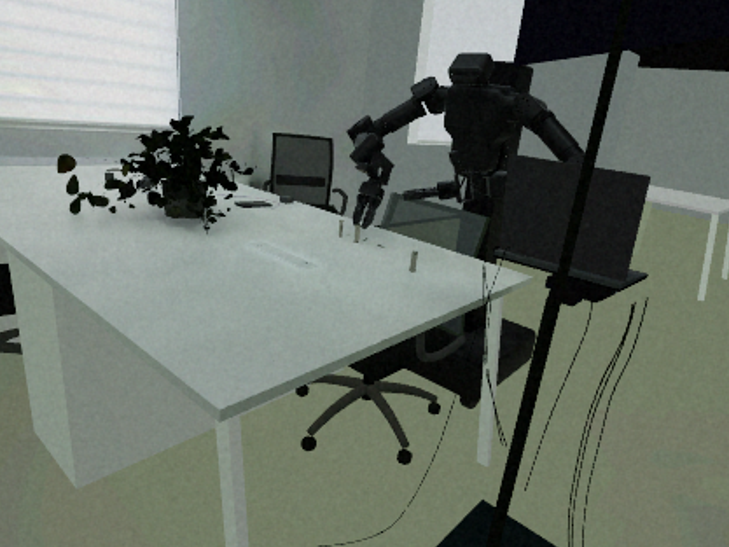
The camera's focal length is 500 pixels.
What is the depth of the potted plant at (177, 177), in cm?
184.8
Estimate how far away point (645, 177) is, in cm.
99.5
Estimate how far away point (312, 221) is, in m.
2.053
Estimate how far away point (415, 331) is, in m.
1.194
